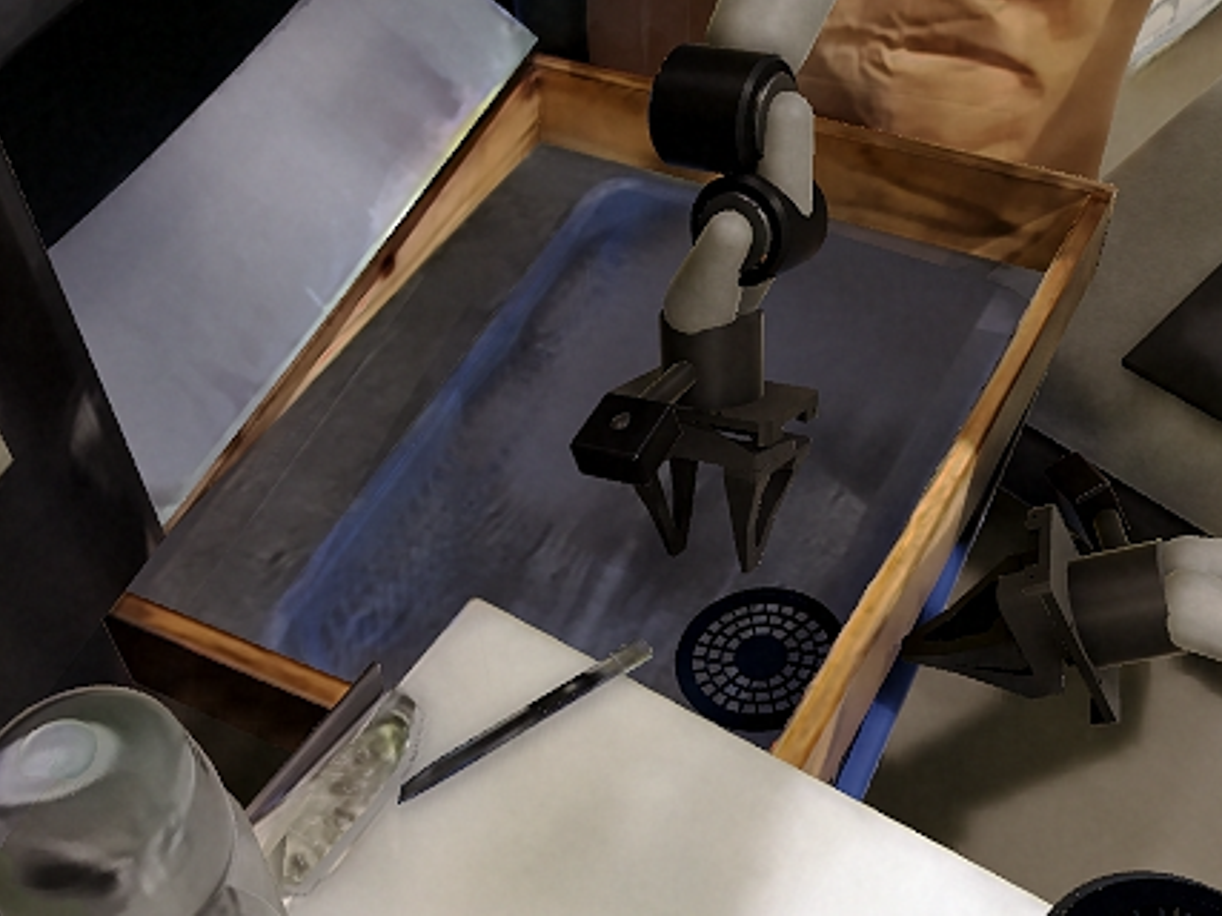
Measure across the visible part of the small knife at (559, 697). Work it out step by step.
Actual size: about 12.8 cm
Endpoints: (401, 793), (646, 646)
Apparent size = sqrt((646 - 401)^2 + (793 - 646)^2) = 286 px
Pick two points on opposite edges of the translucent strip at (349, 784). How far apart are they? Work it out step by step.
Actual size: about 9.1 cm
Endpoints: (283, 868), (414, 704)
Apparent size = sqrt((414 - 283)^2 + (868 - 704)^2) = 210 px
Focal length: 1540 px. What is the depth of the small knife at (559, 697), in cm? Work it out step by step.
Depth = focal length * actual size / apparent size = 1540 * 12.8 / 286 = 68.9 cm
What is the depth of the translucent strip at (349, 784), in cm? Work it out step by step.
Depth = focal length * actual size / apparent size = 1540 * 9.1 / 210 = 66.7 cm
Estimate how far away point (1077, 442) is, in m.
1.121
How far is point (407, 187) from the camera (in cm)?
102.8
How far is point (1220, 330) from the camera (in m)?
1.109
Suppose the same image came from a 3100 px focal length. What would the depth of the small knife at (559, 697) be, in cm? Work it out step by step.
Depth = focal length * actual size / apparent size = 3100 * 12.8 / 286 = 138.7 cm
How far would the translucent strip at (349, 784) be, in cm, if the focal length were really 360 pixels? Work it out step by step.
Depth = focal length * actual size / apparent size = 360 * 9.1 / 210 = 15.6 cm
